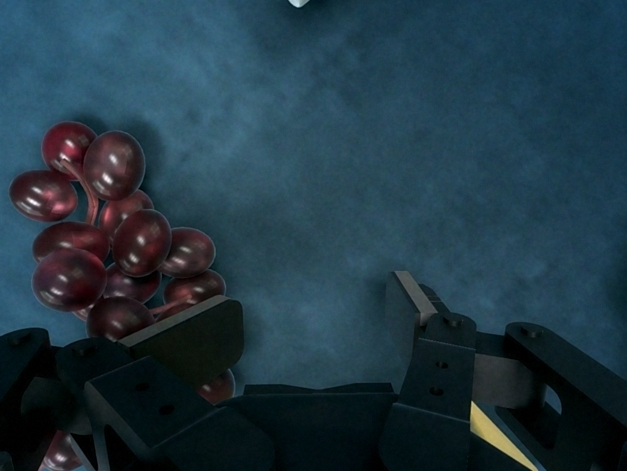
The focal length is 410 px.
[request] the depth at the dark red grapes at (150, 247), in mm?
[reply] 128 millimetres
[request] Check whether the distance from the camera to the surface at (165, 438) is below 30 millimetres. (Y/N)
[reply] N
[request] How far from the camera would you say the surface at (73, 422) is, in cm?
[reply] 9.6 centimetres
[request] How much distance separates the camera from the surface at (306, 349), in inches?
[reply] 6.9 inches
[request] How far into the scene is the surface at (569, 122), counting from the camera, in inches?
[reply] 6.0 inches
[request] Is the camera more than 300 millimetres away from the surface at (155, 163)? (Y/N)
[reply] N
